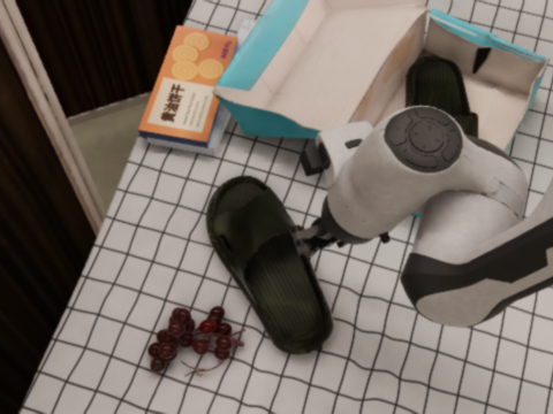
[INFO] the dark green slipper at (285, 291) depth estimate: 1094 millimetres
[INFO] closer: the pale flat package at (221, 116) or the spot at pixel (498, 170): the spot at pixel (498, 170)
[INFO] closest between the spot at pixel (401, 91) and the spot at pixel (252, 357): the spot at pixel (252, 357)
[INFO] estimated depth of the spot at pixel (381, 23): 1239 millimetres
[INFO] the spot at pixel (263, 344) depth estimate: 1075 millimetres
